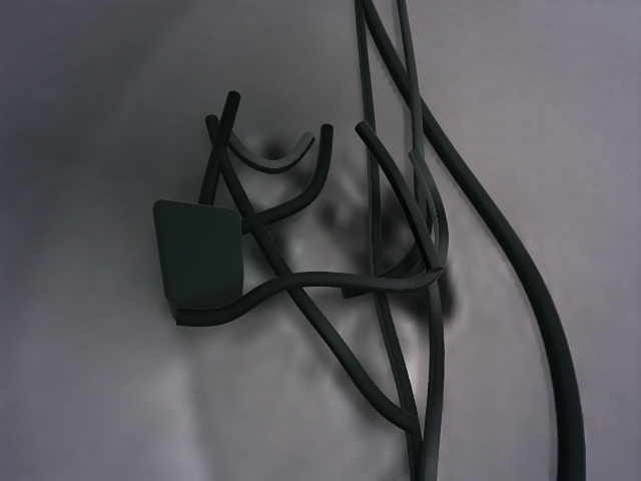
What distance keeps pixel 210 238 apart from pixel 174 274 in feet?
0.064

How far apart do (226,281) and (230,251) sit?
0.042 feet

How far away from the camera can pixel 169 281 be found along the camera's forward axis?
153 mm

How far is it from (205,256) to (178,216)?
0.82 inches

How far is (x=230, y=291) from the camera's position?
16.2 cm

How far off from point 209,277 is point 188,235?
20 millimetres

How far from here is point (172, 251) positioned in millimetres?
159

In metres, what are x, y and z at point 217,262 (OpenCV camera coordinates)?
(-0.040, 0.008, 0.161)

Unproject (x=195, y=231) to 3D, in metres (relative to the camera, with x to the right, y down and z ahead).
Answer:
(-0.050, -0.003, 0.165)

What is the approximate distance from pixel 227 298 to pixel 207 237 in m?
0.025

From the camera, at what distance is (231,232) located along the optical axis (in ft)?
0.550

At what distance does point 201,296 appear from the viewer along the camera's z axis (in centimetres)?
15.6

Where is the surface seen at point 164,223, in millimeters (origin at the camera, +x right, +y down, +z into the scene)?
(-62, -7, 164)

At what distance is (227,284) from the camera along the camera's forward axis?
0.518ft

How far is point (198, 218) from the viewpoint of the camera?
0.168m

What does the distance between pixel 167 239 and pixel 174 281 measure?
0.018 metres

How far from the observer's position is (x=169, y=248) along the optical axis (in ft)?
0.524

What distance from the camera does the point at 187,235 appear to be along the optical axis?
6.43 inches
